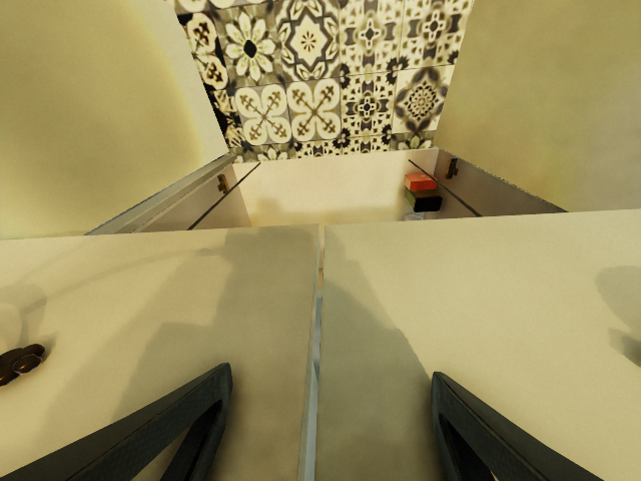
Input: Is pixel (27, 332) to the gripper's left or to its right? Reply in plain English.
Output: Left, as far as I can tell.
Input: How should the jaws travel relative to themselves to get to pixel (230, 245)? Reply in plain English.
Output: The move is 87 mm to the left, 32 mm up and 98 mm forward.
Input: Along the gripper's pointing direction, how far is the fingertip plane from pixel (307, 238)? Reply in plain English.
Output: That'd be 101 mm.
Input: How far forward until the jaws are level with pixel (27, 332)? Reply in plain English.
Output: Approximately 25 mm.
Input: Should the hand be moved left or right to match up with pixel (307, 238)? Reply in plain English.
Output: left
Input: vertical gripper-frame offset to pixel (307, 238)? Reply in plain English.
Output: Moving 38 mm up aligns it.
